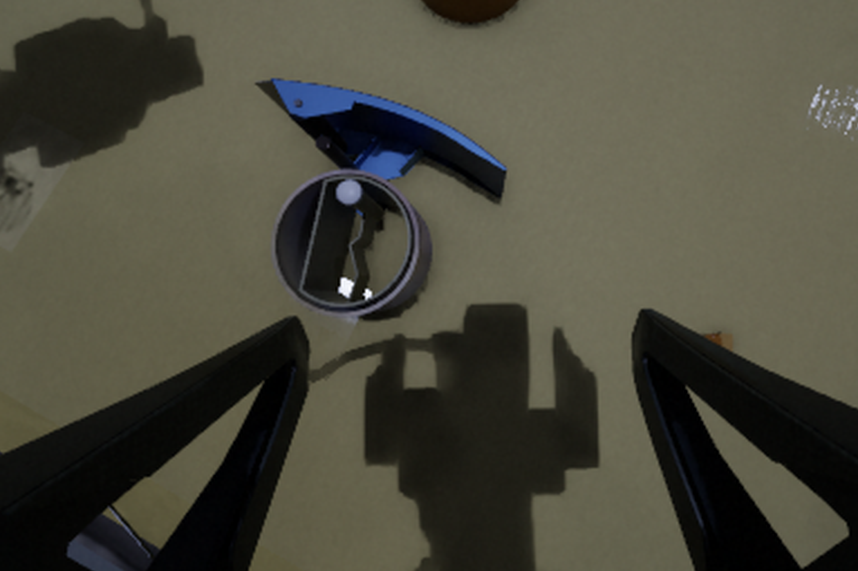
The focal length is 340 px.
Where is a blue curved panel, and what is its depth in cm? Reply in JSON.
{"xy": [352, 124], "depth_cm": 23.5}
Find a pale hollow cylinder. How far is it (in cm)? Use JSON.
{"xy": [292, 249], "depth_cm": 20.4}
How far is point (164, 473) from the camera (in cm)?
22.0
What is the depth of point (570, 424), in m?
0.22
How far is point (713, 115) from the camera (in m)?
0.25
